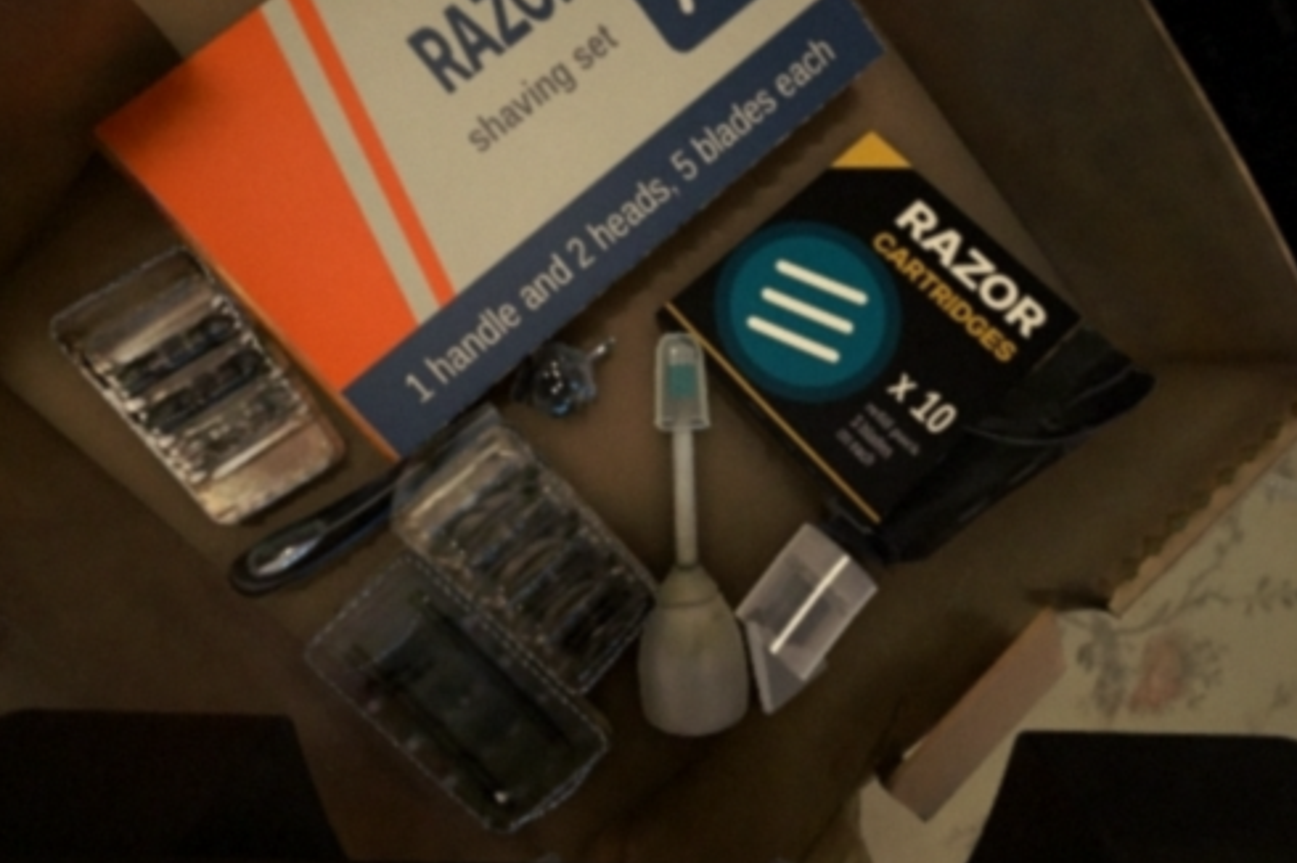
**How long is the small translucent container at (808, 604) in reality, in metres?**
about 0.048 meters

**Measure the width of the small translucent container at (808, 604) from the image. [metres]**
about 0.029 meters

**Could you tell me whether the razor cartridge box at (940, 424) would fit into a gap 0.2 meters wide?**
yes

